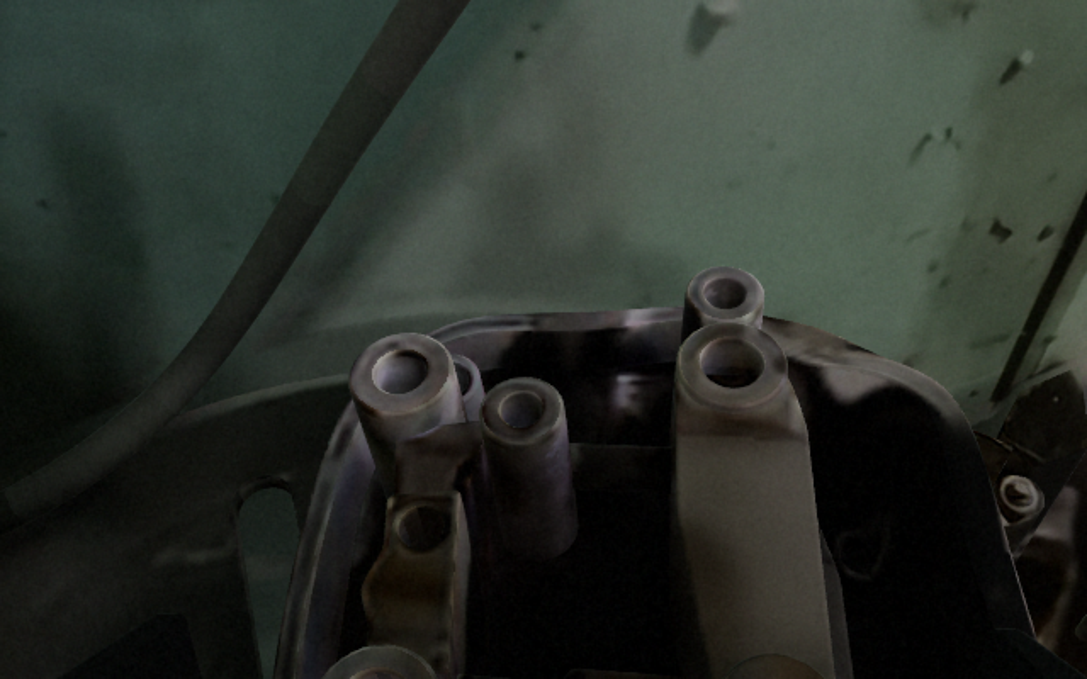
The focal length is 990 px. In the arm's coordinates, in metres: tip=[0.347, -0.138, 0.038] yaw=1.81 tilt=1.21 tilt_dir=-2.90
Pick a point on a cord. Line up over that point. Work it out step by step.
Cord: pixel (286, 236)
Going straight down, the gripper lands: below the picture
Error right in the picture ~ -0.063 m
Error up in the picture ~ 0.102 m
Picture right, in the arm's axes = (cos(yaw), sin(yaw)) = (cos(1.81), sin(1.81)) = (-0.237, 0.972)
Picture up, in the arm's axes = (-sin(yaw), cos(yaw)) = (-0.972, -0.237)
Move = error right * picture right + error up * picture up = -0.063 * (-0.237, 0.972) + 0.102 * (-0.972, -0.237) = (-0.084, -0.085) m
Target = tip + move = (0.347, -0.138) + (-0.084, -0.085) = (0.263, -0.223) m
Length of the move = sqrt((-0.084)**2 + (-0.085)**2) = 0.120 m
Lined up to begin with (within 0.02 m)? 0.120 >= 0.02, so no
